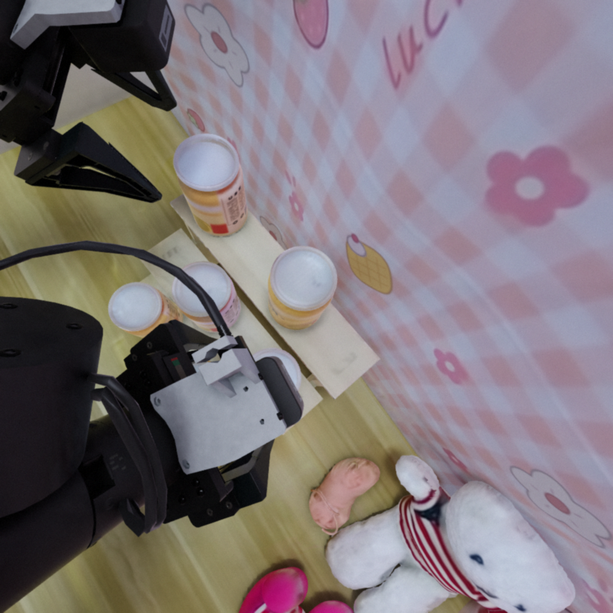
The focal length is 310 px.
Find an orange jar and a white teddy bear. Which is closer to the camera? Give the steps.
Orange jar: at (211, 163), depth ≈ 29.5 cm
White teddy bear: at (496, 536), depth ≈ 32.5 cm
Comparison: 29.5 < 32.5
Closer to the camera: orange jar
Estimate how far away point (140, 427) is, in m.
0.119
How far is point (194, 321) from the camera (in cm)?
34.3
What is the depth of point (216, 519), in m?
0.219
